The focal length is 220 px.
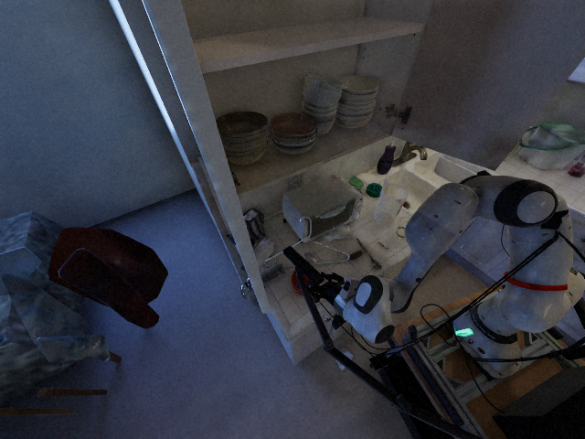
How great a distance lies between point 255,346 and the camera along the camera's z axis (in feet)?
5.422

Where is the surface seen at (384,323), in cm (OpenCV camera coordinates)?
(24.8, 28.0, 58.6)

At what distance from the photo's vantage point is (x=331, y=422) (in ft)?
4.460

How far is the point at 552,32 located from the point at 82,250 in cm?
196.9

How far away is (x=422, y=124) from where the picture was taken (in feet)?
2.725

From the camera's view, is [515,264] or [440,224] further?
[515,264]

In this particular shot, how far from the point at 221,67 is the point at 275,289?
838 mm

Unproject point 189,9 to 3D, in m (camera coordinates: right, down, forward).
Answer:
(-0.273, -0.557, 0.577)

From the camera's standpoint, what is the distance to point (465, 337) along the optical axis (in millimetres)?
813

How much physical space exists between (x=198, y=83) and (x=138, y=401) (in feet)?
6.860

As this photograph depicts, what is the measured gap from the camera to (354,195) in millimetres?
1104

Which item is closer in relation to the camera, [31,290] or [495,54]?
[495,54]

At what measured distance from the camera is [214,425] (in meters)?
1.365

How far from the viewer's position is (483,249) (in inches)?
70.79

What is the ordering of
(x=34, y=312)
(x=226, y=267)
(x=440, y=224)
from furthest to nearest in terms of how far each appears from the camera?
(x=226, y=267) → (x=34, y=312) → (x=440, y=224)

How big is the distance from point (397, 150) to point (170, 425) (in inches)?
94.25

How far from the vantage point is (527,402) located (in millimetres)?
675
